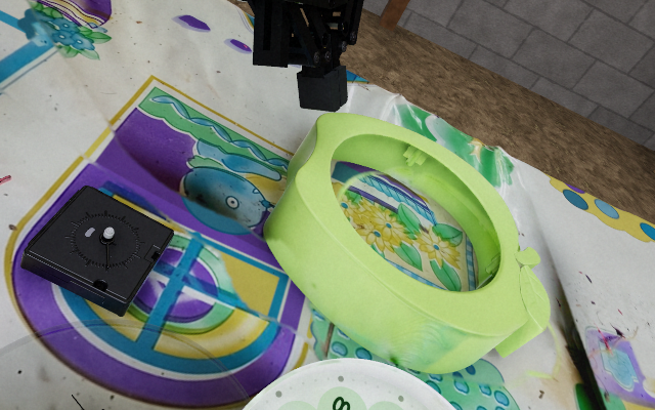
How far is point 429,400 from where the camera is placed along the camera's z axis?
227 millimetres

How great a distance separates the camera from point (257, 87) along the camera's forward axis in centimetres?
39.0

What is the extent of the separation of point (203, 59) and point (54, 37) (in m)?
0.094

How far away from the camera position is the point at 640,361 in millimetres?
376

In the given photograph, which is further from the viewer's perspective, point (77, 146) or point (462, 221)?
point (462, 221)

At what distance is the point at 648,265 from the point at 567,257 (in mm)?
105

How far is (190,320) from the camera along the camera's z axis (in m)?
0.247

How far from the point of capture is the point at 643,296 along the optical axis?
17.18 inches

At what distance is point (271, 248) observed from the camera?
292 millimetres

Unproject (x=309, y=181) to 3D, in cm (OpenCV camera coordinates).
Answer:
(-0.9, -1.2, 28.0)

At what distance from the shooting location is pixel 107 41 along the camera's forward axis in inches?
13.43

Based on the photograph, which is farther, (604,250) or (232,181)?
(604,250)

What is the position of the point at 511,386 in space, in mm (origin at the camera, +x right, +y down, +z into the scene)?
(108, 107, 312)

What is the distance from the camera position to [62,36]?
326 millimetres

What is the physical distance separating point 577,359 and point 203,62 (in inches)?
12.84

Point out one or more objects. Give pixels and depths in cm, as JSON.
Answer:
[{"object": "black clock movement", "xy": [80, 248], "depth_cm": 22.7}]

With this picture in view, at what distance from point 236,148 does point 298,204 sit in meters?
0.089

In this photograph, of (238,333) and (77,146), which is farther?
(77,146)
